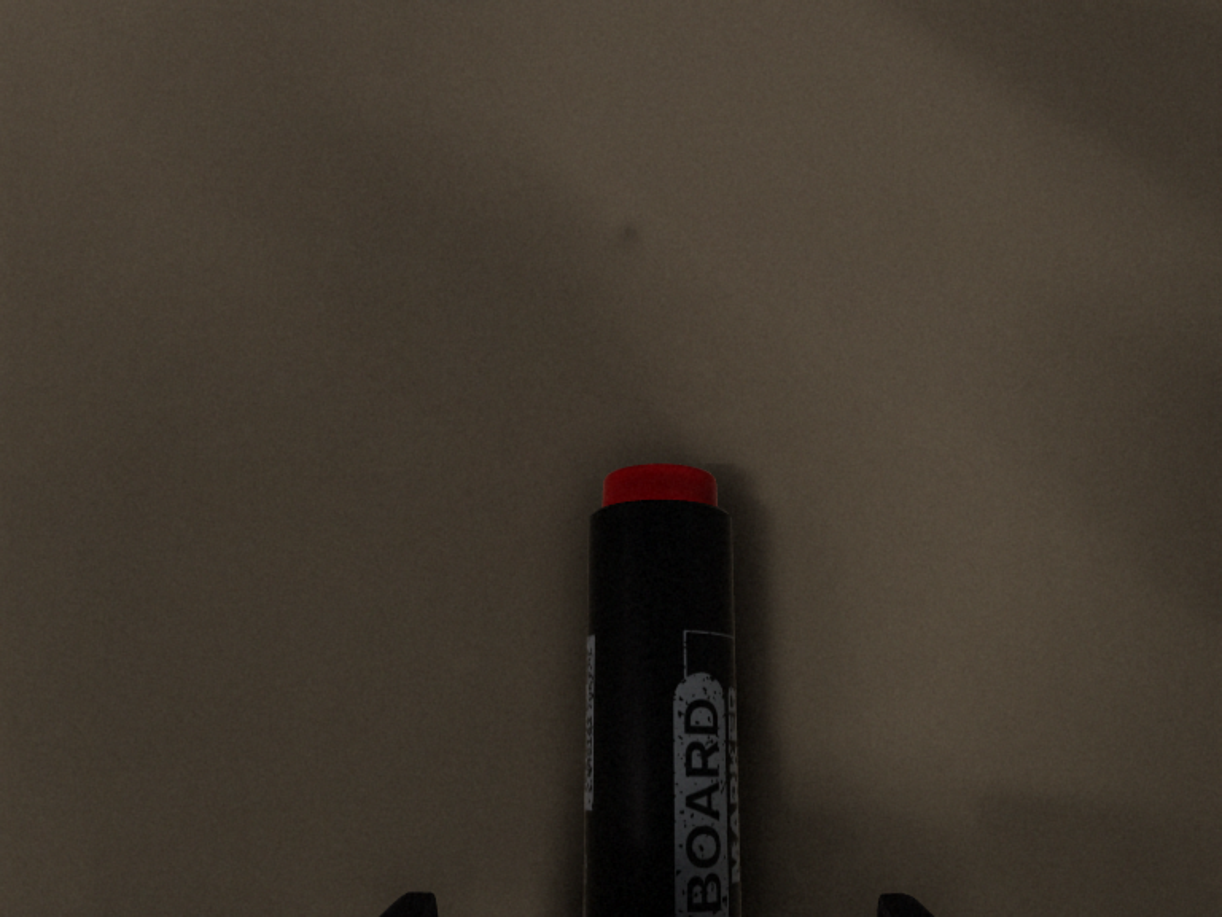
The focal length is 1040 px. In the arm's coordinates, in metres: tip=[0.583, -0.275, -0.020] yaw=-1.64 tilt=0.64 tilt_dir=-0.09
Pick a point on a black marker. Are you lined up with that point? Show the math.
Black marker: pixel (643, 615)
Going straight down, the gripper lands: below the image
Error right in the image: about 0.000 m
Error up in the image: about 0.034 m
Image right, in the arm's axes = (cos(yaw), sin(yaw)) = (cos(-1.64), sin(-1.64)) = (-0.069, -0.998)
Image up, in the arm's axes = (-sin(yaw), cos(yaw)) = (0.998, -0.069)
Move = error right * image right + error up * image up = 0.000 * (-0.069, -0.998) + 0.034 * (0.998, -0.069) = (0.034, -0.002) m
New position = tip + move = (0.583, -0.275) + (0.034, -0.002) = (0.617, -0.277) m
Length of the move = sqrt(0.034^2 + (-0.002)^2) = 0.034 m
Lined up (within 0.02 m)? 0.034 >= 0.02, so no
